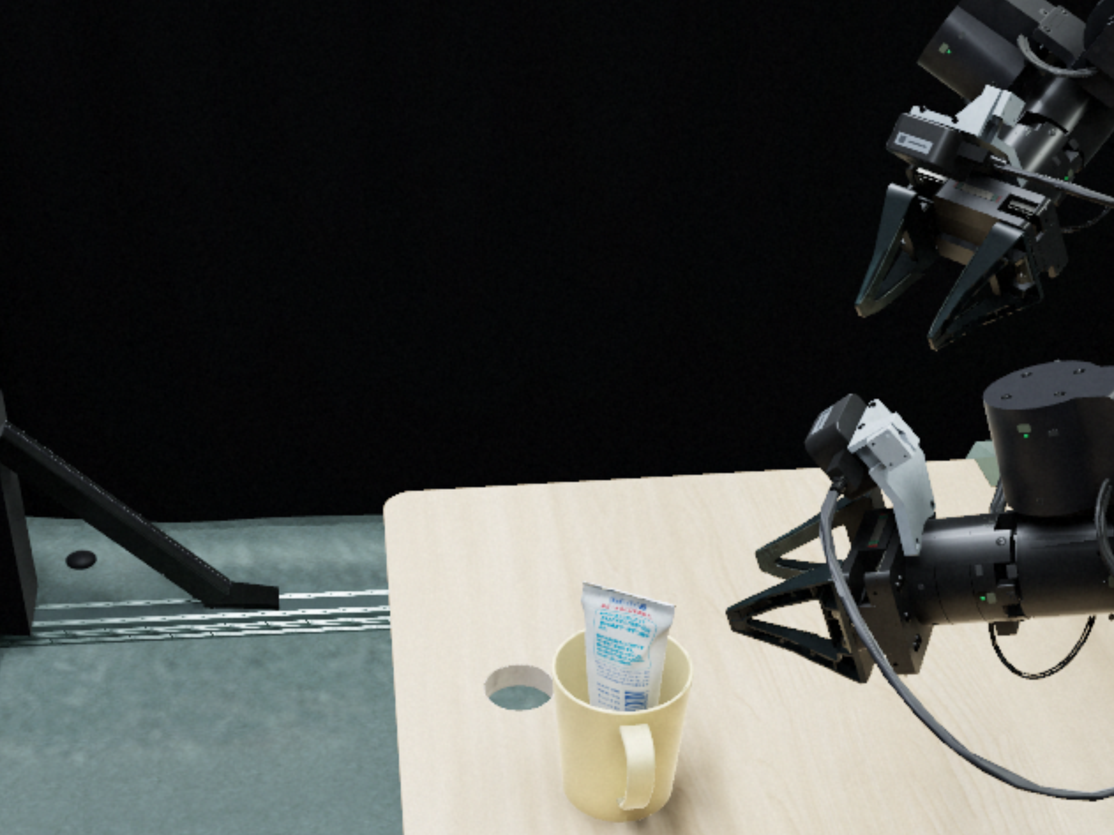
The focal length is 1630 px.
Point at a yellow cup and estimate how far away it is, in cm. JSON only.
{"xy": [615, 784], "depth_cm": 101.1}
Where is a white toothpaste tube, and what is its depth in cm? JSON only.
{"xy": [620, 645], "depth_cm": 98.2}
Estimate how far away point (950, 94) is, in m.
2.170
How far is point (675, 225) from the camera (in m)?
2.206
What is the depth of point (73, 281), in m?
2.232
